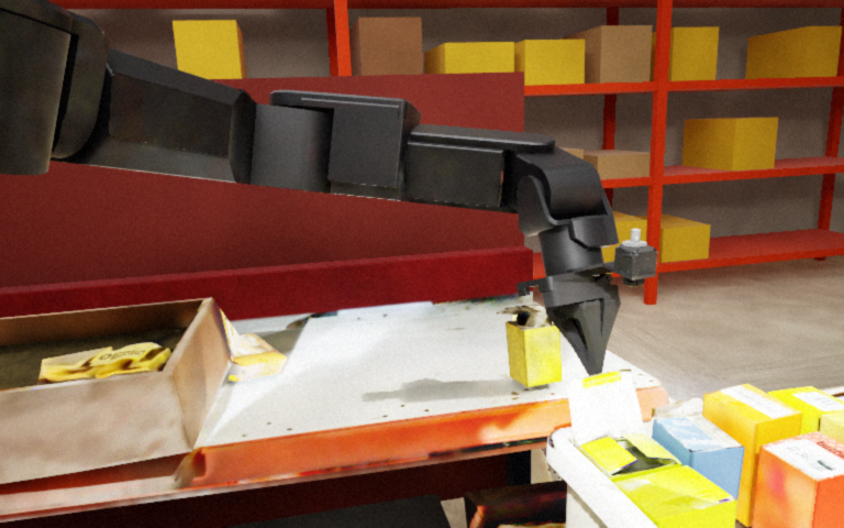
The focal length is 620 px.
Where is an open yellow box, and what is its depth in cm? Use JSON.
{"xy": [543, 361], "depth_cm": 77.0}
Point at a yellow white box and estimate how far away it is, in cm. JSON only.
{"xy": [252, 364], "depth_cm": 84.1}
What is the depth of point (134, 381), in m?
0.621
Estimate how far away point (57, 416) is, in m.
0.616
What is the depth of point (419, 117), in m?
0.703
